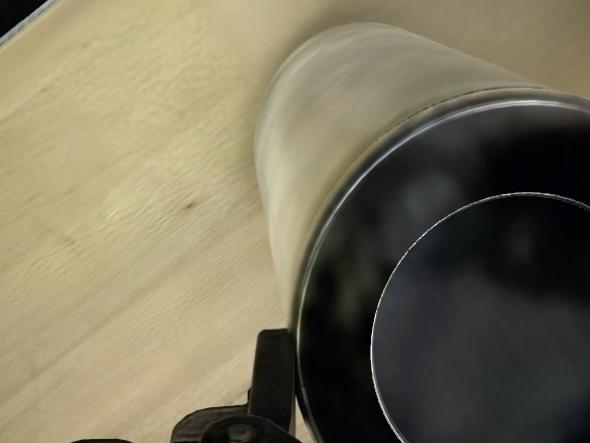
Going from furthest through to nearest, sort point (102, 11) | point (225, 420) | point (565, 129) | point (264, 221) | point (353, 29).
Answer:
point (264, 221), point (102, 11), point (353, 29), point (565, 129), point (225, 420)

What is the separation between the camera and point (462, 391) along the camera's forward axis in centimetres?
15.4

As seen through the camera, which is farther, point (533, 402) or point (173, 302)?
point (173, 302)

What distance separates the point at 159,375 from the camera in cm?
32.8

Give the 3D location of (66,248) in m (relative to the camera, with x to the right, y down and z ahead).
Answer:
(-0.089, 0.010, 0.311)

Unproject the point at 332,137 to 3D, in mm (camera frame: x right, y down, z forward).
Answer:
(8, -17, 168)

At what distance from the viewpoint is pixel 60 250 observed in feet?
1.021

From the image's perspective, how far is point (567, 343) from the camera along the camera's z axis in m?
0.152

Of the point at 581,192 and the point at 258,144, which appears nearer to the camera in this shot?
the point at 581,192

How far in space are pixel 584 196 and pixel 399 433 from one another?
56mm

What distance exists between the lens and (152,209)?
311 mm

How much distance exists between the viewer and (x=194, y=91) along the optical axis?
0.301 metres

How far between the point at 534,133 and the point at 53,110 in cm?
20.8

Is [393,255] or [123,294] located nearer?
[393,255]

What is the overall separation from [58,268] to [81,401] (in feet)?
0.188

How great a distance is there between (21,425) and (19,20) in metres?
0.893

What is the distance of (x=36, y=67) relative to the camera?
0.293 m

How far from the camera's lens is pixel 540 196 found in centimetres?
14.2

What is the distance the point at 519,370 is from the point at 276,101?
131 mm

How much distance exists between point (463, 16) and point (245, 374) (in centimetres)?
16.4

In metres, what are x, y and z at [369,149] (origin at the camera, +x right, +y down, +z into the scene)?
(0.013, -0.012, 0.141)

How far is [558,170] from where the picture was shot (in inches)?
5.47

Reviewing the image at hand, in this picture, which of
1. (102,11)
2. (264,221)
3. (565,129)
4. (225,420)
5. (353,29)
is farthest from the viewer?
(264,221)
